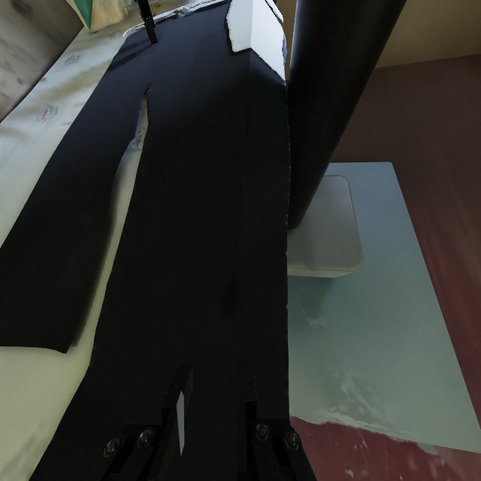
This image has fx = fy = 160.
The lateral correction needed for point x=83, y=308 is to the left.
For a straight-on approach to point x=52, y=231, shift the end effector 22 cm to the left and 6 cm up.
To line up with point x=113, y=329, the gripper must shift left.
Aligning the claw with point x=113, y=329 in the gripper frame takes 10 cm to the left and 2 cm down.
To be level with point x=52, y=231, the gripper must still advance 12 cm.
